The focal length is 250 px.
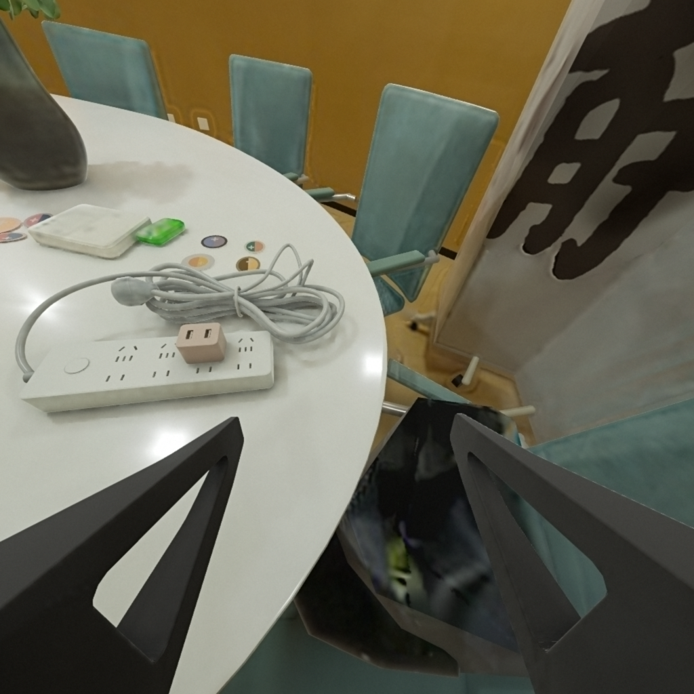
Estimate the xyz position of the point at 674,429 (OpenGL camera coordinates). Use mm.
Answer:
(379, -95, -292)

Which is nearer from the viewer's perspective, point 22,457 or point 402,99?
point 22,457

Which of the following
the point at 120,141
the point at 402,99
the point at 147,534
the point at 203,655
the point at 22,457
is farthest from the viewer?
the point at 120,141

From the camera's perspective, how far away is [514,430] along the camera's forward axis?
1.205ft

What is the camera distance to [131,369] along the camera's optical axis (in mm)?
264

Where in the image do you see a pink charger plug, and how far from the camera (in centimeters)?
(204, 348), 26.1 centimeters

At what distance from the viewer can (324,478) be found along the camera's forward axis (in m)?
0.245

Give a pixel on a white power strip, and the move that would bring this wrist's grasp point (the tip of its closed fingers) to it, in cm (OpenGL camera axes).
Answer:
(120, 374), offset (-23.3, 0.5, -15.2)

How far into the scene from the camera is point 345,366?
0.336m

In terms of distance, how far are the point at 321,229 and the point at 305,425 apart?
0.476 m

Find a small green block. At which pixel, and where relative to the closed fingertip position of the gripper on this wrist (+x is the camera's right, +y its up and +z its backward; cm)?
(167, 226), offset (-34.5, 26.5, -37.9)

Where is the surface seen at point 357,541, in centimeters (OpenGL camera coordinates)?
(1.3, -24.6, -32.0)

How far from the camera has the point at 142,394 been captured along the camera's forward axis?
26.1 centimetres

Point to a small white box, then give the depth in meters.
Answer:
[93, 234], 0.433 meters

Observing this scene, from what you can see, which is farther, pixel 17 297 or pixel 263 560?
pixel 17 297

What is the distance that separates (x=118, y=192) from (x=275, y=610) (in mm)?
848

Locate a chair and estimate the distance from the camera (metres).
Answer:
[400, 191], 0.890 metres

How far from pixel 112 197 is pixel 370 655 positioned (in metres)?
0.964

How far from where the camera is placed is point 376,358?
35.1cm

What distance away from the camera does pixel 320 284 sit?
44.9cm

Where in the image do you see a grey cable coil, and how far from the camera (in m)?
(183, 295), 0.311 m

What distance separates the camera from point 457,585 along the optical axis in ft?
0.969

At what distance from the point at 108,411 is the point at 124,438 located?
0.040 m
